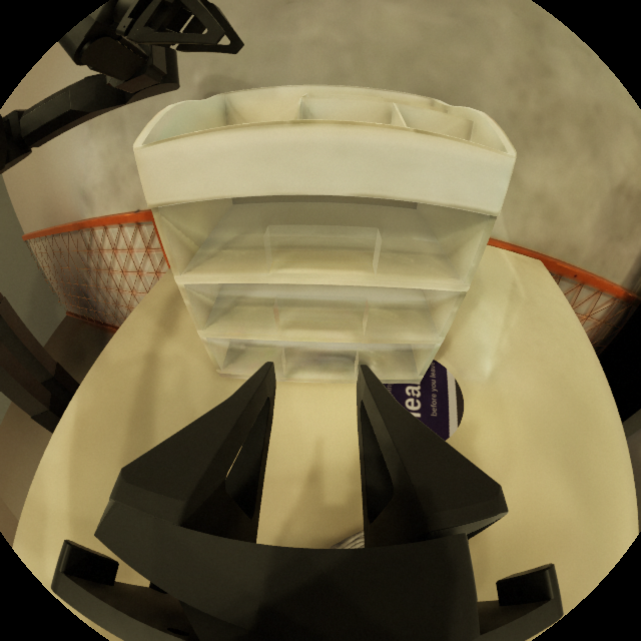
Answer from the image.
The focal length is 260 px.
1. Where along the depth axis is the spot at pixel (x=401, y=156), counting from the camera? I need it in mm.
115 millimeters
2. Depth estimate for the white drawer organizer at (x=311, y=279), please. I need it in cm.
17.9 centimeters
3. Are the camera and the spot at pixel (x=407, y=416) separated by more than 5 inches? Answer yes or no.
no
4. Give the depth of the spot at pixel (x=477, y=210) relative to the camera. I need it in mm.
132 millimeters
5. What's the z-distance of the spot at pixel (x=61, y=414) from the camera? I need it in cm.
37.1 centimeters
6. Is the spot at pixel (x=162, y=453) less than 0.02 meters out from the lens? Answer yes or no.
no
